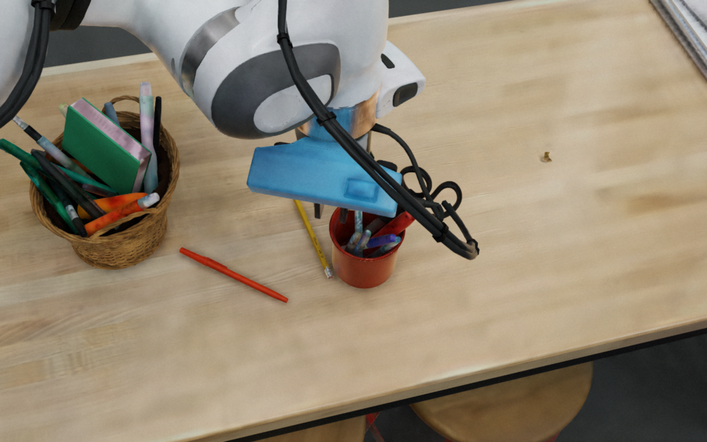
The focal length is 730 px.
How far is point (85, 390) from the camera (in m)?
0.820
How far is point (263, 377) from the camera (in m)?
0.837
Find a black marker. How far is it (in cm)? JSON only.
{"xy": [93, 214], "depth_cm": 80.9}
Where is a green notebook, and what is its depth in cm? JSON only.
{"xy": [101, 157], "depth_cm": 82.8}
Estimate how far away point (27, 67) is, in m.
0.392
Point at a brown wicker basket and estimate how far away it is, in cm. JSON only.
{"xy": [133, 243], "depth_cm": 84.9}
